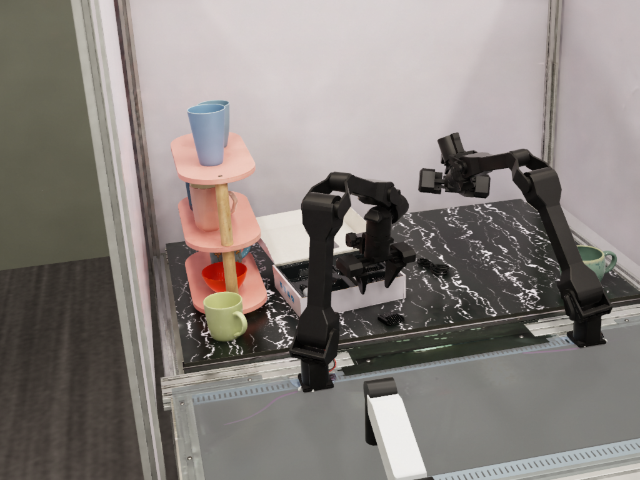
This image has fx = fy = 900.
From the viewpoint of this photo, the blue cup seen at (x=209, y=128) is 206 centimetres away.
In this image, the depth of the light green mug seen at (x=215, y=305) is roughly 211 centimetres.
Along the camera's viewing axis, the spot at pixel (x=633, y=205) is 237 centimetres out.
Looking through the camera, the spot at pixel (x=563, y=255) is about 197 centimetres away.
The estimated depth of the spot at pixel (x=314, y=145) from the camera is 263 centimetres.
